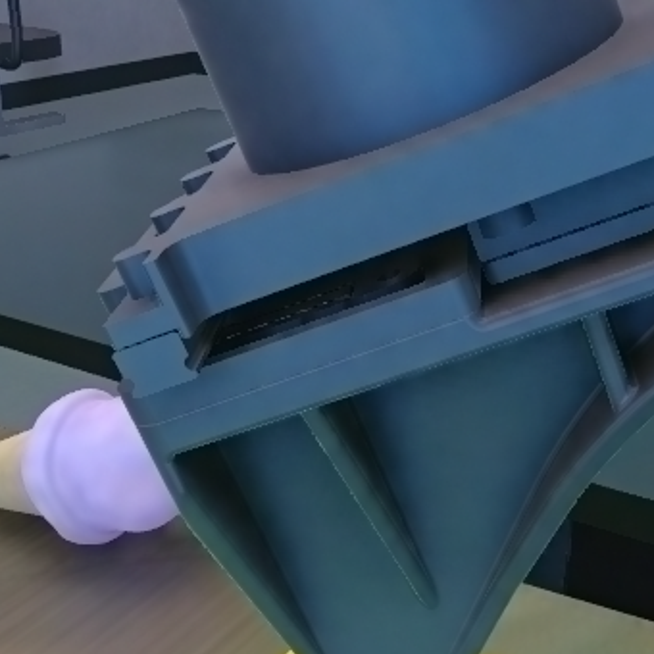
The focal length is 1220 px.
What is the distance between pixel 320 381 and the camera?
156 millimetres

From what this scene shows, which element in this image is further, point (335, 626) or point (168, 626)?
point (168, 626)

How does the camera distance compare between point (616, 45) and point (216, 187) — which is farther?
point (216, 187)

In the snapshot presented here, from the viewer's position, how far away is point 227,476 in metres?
0.181

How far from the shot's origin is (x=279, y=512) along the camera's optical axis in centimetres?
18.5

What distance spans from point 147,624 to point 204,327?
0.507 ft

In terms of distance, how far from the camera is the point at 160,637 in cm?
28.9

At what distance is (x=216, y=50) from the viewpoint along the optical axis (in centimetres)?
16.0

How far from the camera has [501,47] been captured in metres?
0.147

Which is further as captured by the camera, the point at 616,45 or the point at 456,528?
the point at 456,528

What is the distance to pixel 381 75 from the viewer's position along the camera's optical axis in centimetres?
14.8

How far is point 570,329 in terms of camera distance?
0.168m

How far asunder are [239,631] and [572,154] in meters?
0.184

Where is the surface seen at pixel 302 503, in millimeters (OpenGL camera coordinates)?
(-4, -27, -184)

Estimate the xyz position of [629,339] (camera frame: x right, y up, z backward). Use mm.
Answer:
(42, -2, -168)

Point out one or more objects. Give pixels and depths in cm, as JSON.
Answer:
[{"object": "purple ice cream cone", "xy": [100, 451], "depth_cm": 30.6}]

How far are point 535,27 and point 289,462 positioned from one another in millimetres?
72
